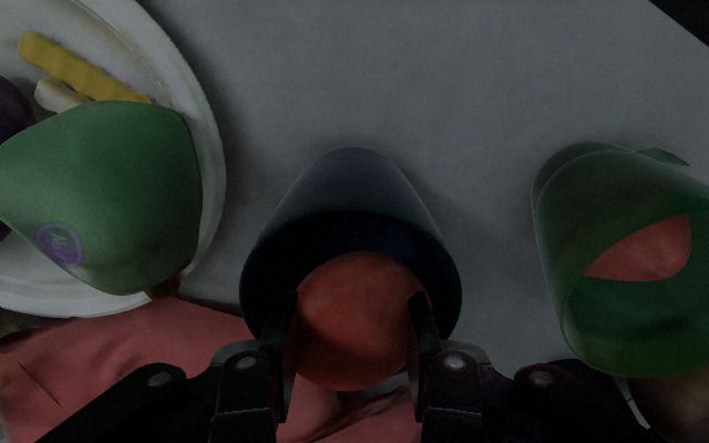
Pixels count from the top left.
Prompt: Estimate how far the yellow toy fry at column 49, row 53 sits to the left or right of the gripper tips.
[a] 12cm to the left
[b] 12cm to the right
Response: [a]

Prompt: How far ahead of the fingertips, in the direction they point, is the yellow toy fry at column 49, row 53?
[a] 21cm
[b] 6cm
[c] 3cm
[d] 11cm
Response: [b]

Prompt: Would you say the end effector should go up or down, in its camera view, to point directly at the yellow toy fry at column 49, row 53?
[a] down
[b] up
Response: [b]

